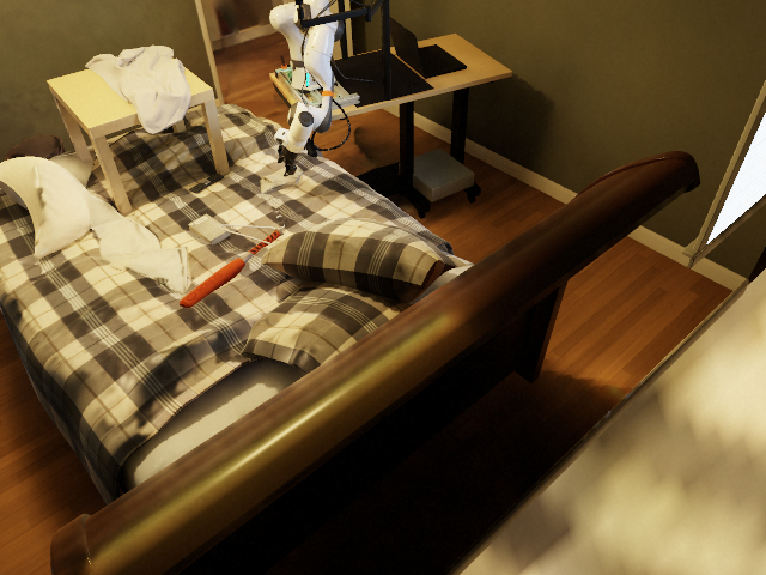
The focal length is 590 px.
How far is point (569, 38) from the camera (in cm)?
314.4
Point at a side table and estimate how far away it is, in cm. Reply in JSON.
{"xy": [76, 100], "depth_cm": 255.2}
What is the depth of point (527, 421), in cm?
255.6
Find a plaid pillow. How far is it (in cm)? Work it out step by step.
Position in the image: (346, 258)
Edge pixels: (284, 239), (445, 272)
Size in pixels = sqrt((445 - 284)^2 + (272 - 239)^2) = 164 px
Real size: about 59.6 cm
Distance = focal length * real size / size in pixels = 590 * 59.6 / 164 = 214.4 cm
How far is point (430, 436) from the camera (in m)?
2.373
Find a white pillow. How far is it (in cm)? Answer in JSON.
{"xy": [40, 193], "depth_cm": 241.2}
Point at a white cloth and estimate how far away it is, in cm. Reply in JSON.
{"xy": [149, 261], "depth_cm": 239.2}
